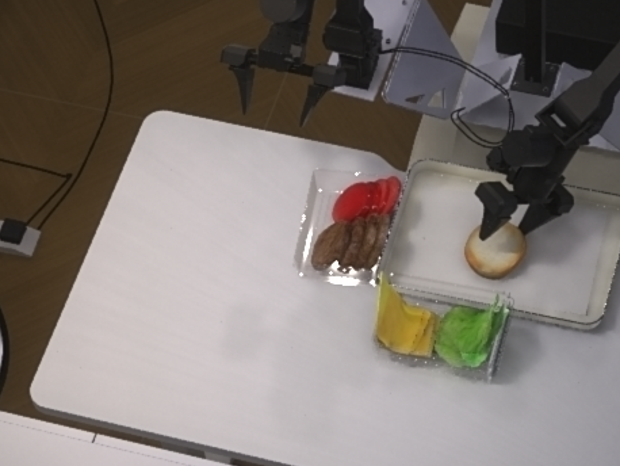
[request] I need to know: is the brown hamburger patty near (x=370, y=241) over 3 m from the camera? (Y/N)
[reply] Y
[request] What distance separates the cream baking tray near (x=616, y=214) from the camera in meters?
[reply] 4.29 m
[request] Say whether the spot at (x=539, y=375) is located less than 7 m from the camera that shot this. (Y/N)
[reply] Y
